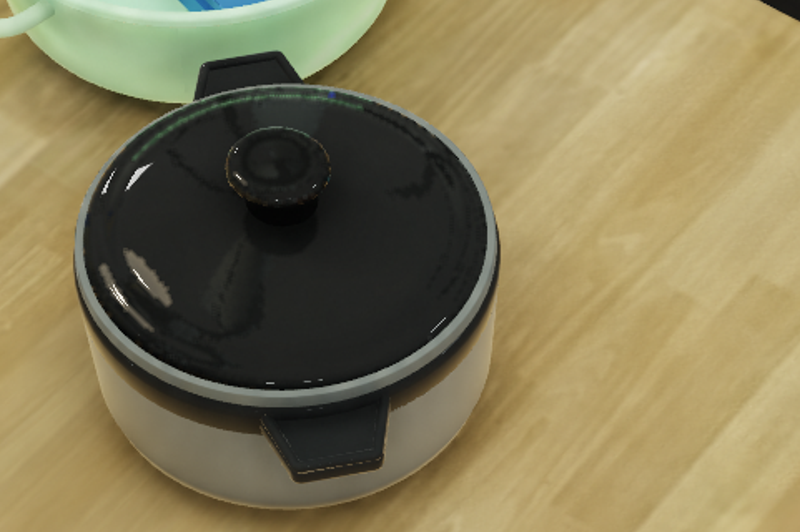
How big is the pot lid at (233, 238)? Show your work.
Actual span: about 11.9 cm
Edges: (83, 238), (486, 238)
Span in pixels = 486 - 83 = 403 px
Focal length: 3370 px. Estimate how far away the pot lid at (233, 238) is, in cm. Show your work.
Distance = focal length * actual span / span in pixels = 3370 * 11.9 / 403 = 99.5 cm
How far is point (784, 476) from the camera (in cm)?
101.1
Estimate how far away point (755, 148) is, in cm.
110.4
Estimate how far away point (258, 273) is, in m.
0.974
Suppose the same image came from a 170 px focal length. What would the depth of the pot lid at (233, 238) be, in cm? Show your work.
Distance = focal length * actual span / span in pixels = 170 * 11.9 / 403 = 5.0 cm
